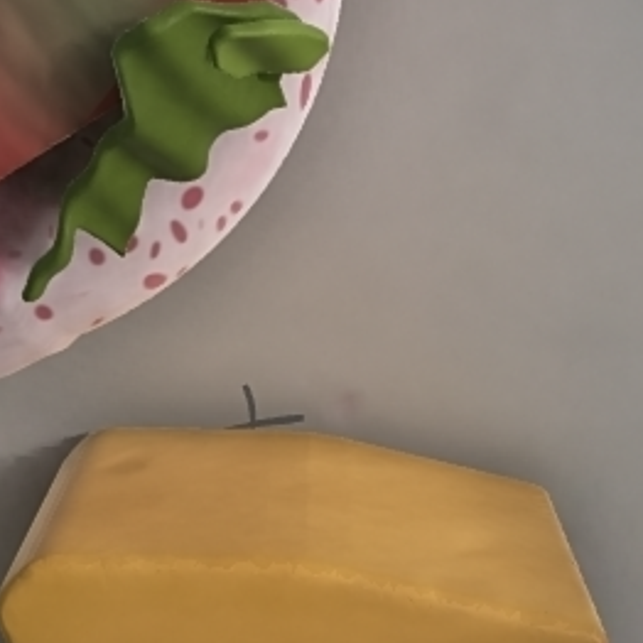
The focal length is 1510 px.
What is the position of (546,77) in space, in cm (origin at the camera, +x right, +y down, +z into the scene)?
(2.1, -2.3, 13.8)

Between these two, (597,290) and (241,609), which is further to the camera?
(597,290)

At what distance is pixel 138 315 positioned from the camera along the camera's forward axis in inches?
5.66

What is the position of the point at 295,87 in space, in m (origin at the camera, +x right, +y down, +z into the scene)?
(-0.002, -0.017, 0.108)

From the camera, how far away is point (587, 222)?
5.57 inches

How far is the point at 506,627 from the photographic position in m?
0.12

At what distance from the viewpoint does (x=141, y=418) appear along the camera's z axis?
146 millimetres

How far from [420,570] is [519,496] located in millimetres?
25

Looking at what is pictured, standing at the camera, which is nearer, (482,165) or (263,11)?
(263,11)

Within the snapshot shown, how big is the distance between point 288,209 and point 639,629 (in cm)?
5.4

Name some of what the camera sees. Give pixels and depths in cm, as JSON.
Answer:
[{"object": "cheese wedge", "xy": [330, 597], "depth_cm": 11.5}]

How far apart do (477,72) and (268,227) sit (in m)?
0.02

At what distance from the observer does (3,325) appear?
108 mm

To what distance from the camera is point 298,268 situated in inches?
5.61

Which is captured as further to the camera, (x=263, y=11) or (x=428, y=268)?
(x=428, y=268)

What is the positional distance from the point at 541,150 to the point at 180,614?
5.5cm

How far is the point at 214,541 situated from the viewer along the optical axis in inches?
4.65

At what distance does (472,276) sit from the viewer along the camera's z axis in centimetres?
14.3
